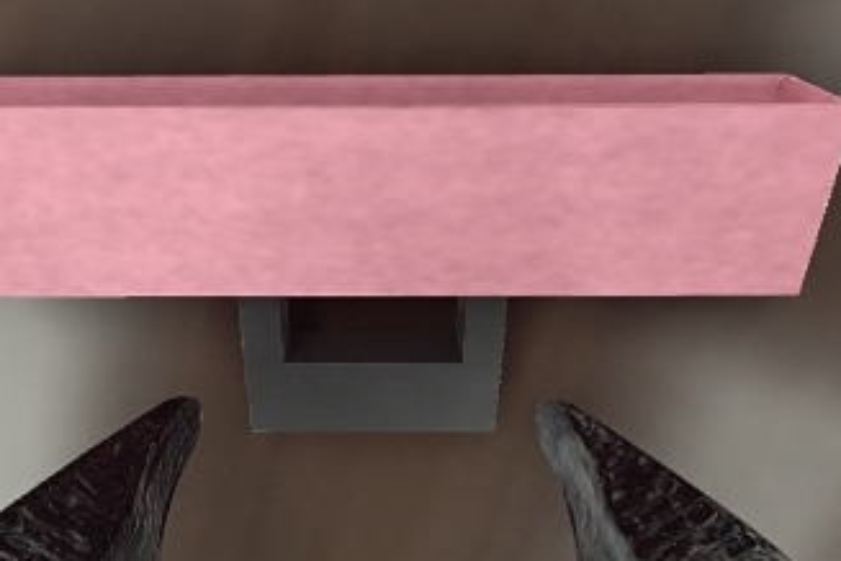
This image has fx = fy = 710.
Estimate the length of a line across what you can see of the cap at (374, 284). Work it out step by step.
Actual span ≈ 7.3 cm
Endpoints: (374, 74), (374, 432)
Span in pixels = 432 − 74 = 358 px
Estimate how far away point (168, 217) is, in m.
0.124
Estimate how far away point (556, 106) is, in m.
0.115
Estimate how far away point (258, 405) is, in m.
0.149
